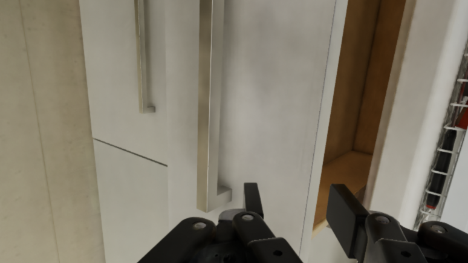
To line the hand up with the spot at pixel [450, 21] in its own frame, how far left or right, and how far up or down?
right 18.1 cm / up 10.5 cm
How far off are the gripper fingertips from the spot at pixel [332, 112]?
43.1 cm
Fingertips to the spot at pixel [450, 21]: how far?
27.5 cm
